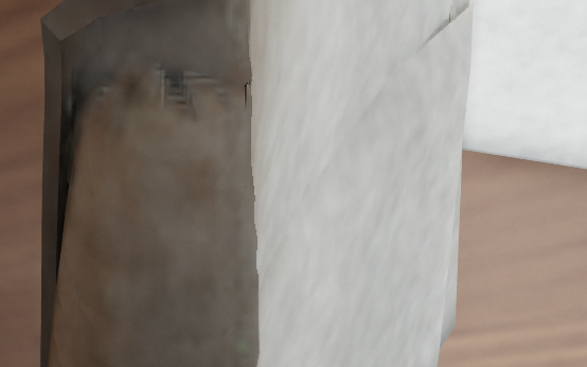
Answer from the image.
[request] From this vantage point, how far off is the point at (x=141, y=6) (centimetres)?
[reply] Roughly 9.0 cm.
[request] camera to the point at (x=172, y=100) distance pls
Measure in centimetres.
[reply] Roughly 8.9 cm.
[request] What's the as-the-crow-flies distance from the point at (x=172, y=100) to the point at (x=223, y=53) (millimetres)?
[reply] Roughly 4 mm.
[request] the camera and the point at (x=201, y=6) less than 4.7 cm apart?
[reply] No.
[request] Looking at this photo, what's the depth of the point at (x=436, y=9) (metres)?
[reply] Roughly 0.182 m.
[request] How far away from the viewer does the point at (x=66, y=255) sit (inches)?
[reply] Roughly 3.4 in.
